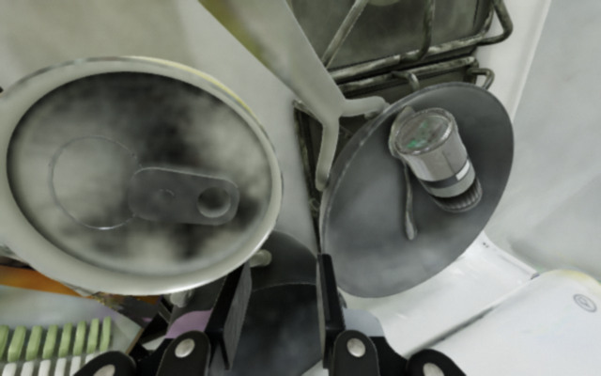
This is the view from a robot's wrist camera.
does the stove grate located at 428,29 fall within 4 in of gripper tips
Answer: no
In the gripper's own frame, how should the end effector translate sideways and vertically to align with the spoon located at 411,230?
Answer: 5.5 in to the right and 2.8 in down
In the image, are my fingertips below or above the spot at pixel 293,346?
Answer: above
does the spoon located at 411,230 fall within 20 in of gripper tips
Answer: yes
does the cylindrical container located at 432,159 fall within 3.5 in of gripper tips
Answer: no
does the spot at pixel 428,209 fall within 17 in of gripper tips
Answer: yes
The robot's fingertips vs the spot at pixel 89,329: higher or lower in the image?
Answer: higher
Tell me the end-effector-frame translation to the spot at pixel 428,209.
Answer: 6.3 in to the right, 1.9 in down and 5.8 in forward
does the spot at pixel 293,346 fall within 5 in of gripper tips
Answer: no
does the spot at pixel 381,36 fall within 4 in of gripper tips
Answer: no
